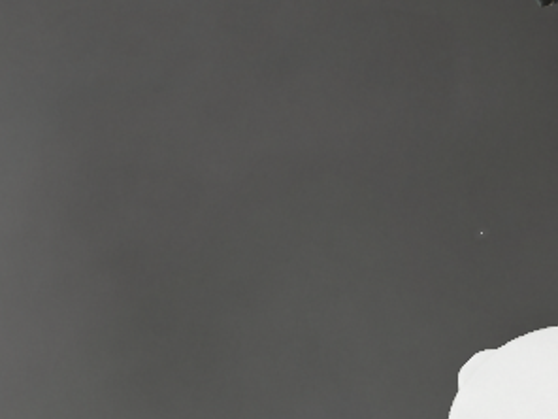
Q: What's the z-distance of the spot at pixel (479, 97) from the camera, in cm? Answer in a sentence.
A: The camera is separated from the spot at pixel (479, 97) by 59.3 cm.
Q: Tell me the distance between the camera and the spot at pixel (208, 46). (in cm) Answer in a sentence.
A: The spot at pixel (208, 46) appears at a camera distance of 61.0 cm.
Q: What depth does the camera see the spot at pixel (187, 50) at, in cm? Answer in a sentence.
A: Looking through the camera, the spot at pixel (187, 50) is about 61.0 cm away.
